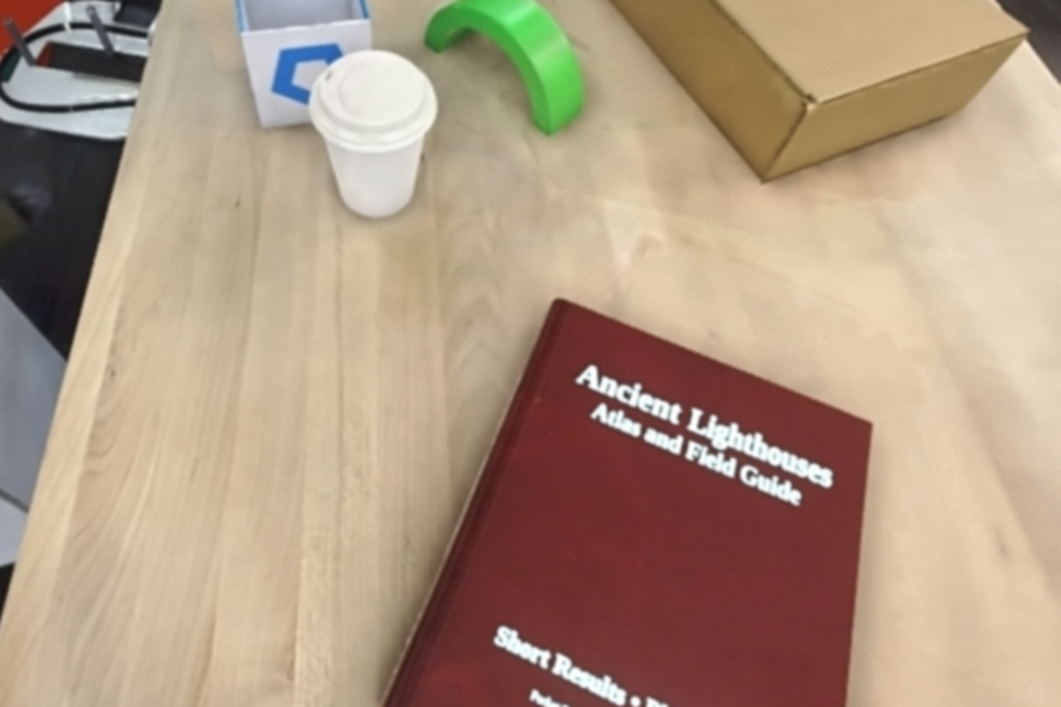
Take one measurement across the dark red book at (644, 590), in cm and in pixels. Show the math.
True size: about 19.9 cm
Opposite edges: (462, 514), (848, 677)
Size in pixels = sqrt((848 - 462)^2 + (677 - 514)^2) = 419 px
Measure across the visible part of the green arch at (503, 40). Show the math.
True size: about 13.0 cm
Opposite edges: (451, 1), (582, 99)
Size in pixels = sqrt((582 - 451)^2 + (99 - 1)^2) = 164 px
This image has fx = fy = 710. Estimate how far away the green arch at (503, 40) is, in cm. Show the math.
Depth = focal length * true size / size in pixels = 710 * 13.0 / 164 = 56.3 cm
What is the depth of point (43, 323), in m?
1.419
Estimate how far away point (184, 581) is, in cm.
38.3
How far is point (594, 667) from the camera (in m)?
0.337
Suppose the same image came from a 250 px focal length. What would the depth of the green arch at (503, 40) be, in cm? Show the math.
Depth = focal length * true size / size in pixels = 250 * 13.0 / 164 = 19.8 cm
